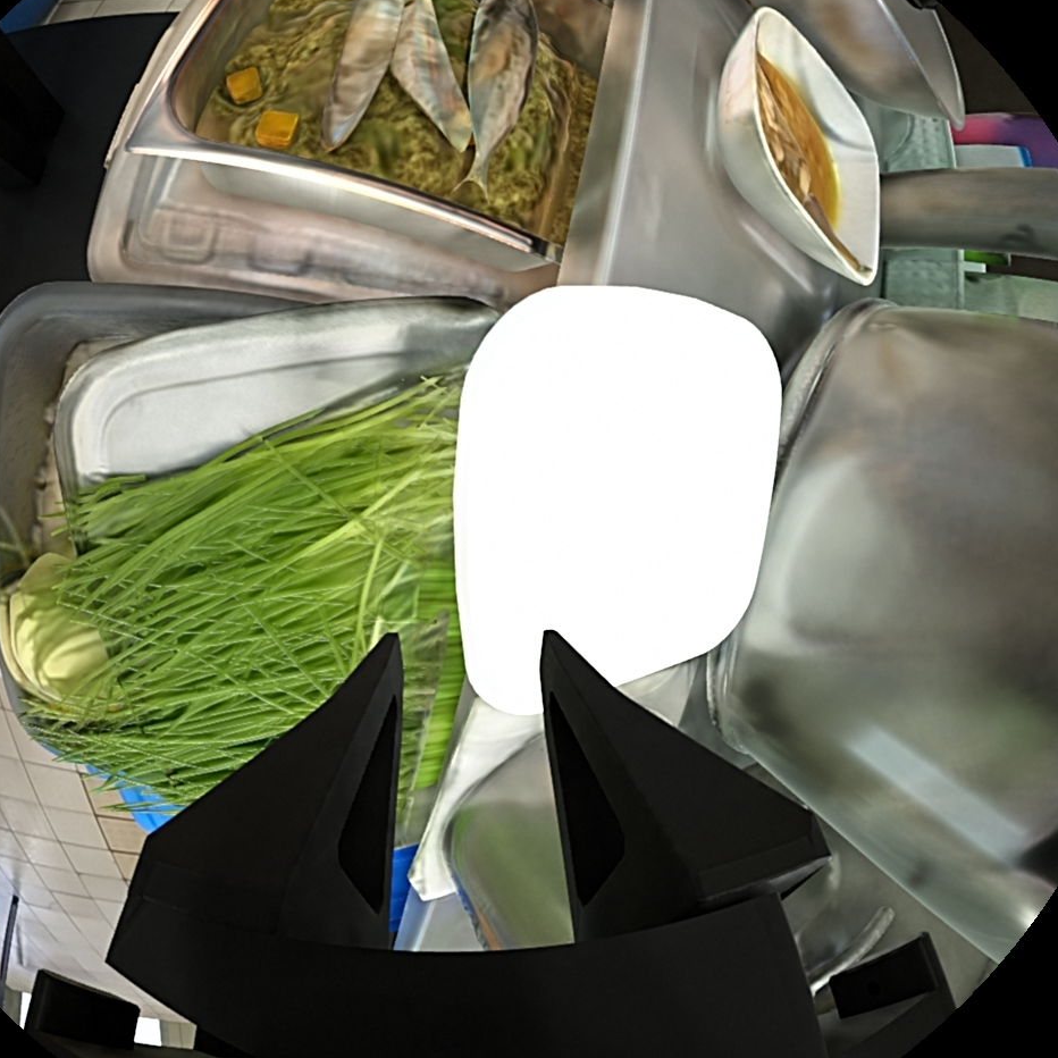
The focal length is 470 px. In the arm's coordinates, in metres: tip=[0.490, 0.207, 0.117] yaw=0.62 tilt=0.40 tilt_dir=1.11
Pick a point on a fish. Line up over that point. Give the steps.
Fish: pixel (371, 53)
Spot straight below the gripper: (349, 472)
Gap right in the image ≈ 0.002 m
Gap up in the image ≈ 0.251 m
Image right, in the arm's axes = (cos(yaw), sin(yaw)) = (cos(0.62), sin(0.62)) = (0.814, 0.581)
Image up, in the arm's axes = (-sin(yaw), cos(yaw)) = (-0.581, 0.814)
Move = gap right * image right + gap up * image up = 0.002 * (0.814, 0.581) + 0.251 * (-0.581, 0.814) = (-0.144, 0.205) m
Target = tip + move = (0.490, 0.207) + (-0.144, 0.205) = (0.346, 0.412) m
Distance to move = sqrt((-0.144)^2 + 0.205^2) = 0.251 m
Lined up to begin with (within 0.02 m)? 0.251 >= 0.02, so no
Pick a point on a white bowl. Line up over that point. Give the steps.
White bowl: pixel (598, 505)
Spot straight below the gripper: (349, 472)
Gap right in the image ≈ 0.090 m
Gap up in the image ≈ 0.006 m (as if seen from straight overhead; perspective puts the point's pixel below the landing spot)
Image right, in the arm's axes = (cos(yaw), sin(yaw)) = (cos(0.62), sin(0.62)) = (0.814, 0.581)
Image up, in the arm's axes = (-sin(yaw), cos(yaw)) = (-0.581, 0.814)
Move = gap right * image right + gap up * image up = 0.090 * (0.814, 0.581) + 0.006 * (-0.581, 0.814) = (0.070, 0.057) m
Target = tip + move = (0.490, 0.207) + (0.070, 0.057) = (0.560, 0.264) m
Distance to move = sqrt(0.070^2 + 0.057^2) = 0.090 m
Lined up to begin with (within 0.02 m)? 0.090 >= 0.02, so no
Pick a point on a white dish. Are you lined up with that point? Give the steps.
White dish: pixel (816, 107)
Spot straight below the gripper: (349, 472)
Gap right in the image ≈ 0.268 m
Gap up in the image ≈ 0.268 m
Image right, in the arm's axes = (cos(yaw), sin(yaw)) = (cos(0.62), sin(0.62)) = (0.814, 0.581)
Image up, in the arm's axes = (-sin(yaw), cos(yaw)) = (-0.581, 0.814)
Move = gap right * image right + gap up * image up = 0.268 * (0.814, 0.581) + 0.268 * (-0.581, 0.814) = (0.062, 0.374) m
Target = tip + move = (0.490, 0.207) + (0.062, 0.374) = (0.552, 0.581) m
Distance to move = sqrt(0.062^2 + 0.374^2) = 0.379 m
Lined up (within 0.02 m)? 0.379 >= 0.02, so no
